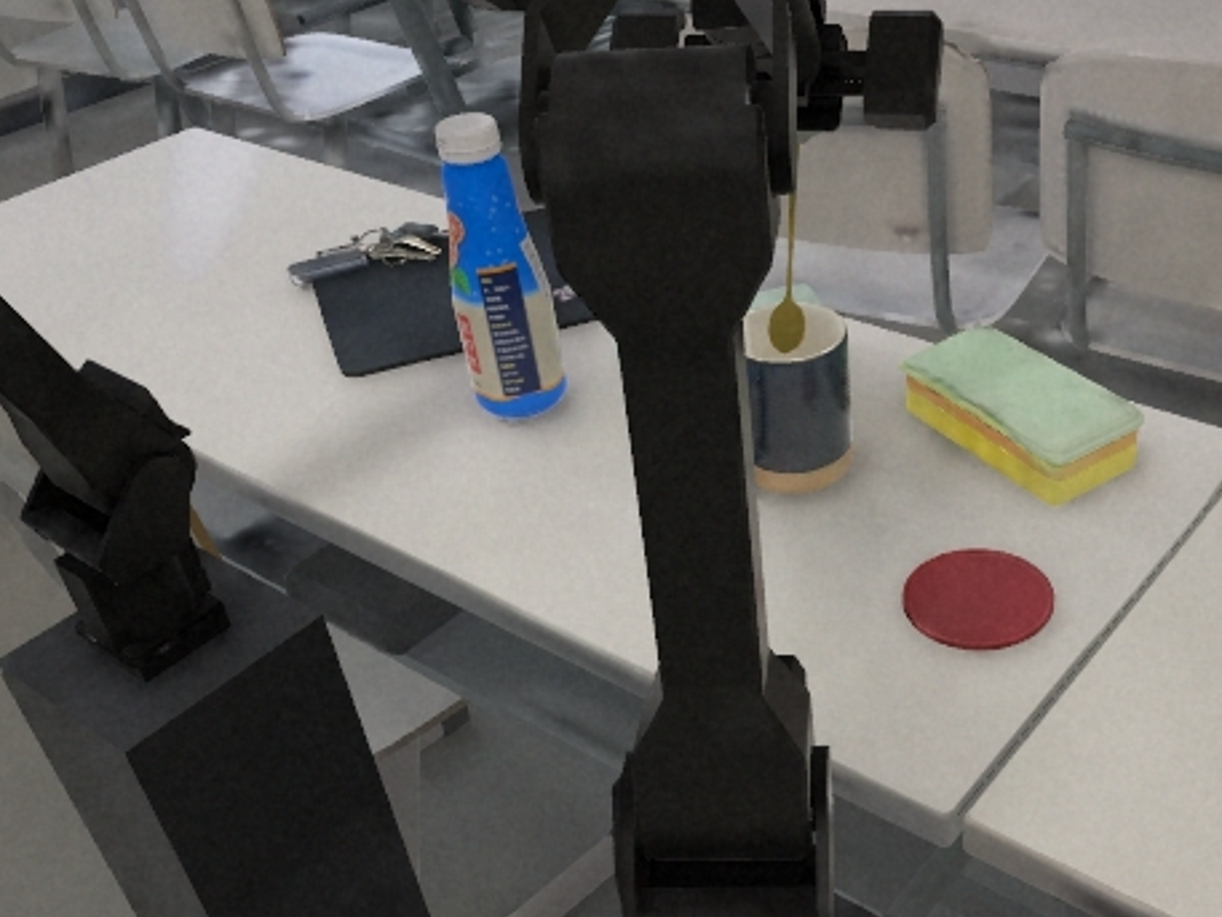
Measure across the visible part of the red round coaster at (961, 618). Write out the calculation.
True size ≈ 9.0 cm
Edges: (901, 598), (1053, 598)
Size in pixels = 1053 - 901 = 152 px
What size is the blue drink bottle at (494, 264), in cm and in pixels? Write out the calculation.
True size ≈ 18.5 cm
Edges: (474, 163), (525, 416)
Size in pixels = sqrt((525 - 474)^2 + (416 - 163)^2) = 258 px
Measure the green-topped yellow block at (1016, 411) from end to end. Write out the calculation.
True size ≈ 16.6 cm
Edges: (914, 355), (1125, 472)
Size in pixels = sqrt((1125 - 914)^2 + (472 - 355)^2) = 241 px
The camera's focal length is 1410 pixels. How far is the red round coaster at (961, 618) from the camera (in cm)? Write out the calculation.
Depth = focal length * true size / size in pixels = 1410 * 9.0 / 152 = 83.5 cm
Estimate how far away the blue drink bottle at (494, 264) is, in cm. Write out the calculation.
Depth = focal length * true size / size in pixels = 1410 * 18.5 / 258 = 101.1 cm
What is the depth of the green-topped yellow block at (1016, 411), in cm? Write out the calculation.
Depth = focal length * true size / size in pixels = 1410 * 16.6 / 241 = 97.1 cm
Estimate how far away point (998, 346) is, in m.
0.985
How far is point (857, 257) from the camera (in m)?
1.994
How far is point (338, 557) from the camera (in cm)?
113.6
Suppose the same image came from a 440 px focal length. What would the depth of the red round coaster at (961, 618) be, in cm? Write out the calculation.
Depth = focal length * true size / size in pixels = 440 * 9.0 / 152 = 26.1 cm
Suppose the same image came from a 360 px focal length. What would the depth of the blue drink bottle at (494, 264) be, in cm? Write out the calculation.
Depth = focal length * true size / size in pixels = 360 * 18.5 / 258 = 25.8 cm
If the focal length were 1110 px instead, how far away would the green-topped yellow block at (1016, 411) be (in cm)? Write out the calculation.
Depth = focal length * true size / size in pixels = 1110 * 16.6 / 241 = 76.5 cm
